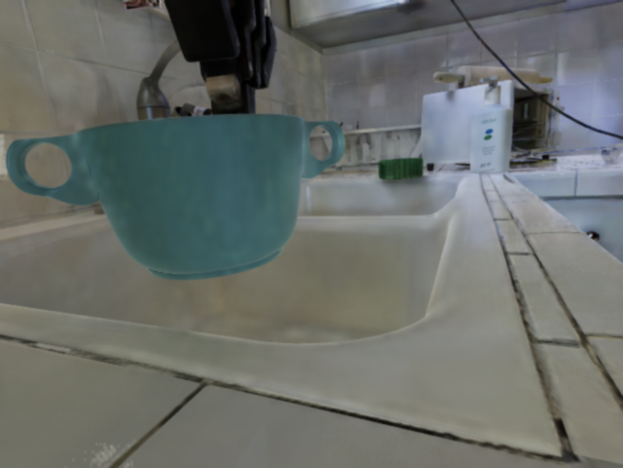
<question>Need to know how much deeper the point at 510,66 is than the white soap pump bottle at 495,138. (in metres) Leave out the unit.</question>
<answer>0.49</answer>
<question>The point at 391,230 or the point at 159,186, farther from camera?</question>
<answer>point at 391,230</answer>
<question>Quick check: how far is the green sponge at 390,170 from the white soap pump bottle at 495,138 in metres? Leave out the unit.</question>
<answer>0.22</answer>
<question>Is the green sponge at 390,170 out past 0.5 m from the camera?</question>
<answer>Yes.</answer>
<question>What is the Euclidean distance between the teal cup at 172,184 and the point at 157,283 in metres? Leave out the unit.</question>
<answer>0.46</answer>
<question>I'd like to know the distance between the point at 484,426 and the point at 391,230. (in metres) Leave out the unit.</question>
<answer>0.40</answer>
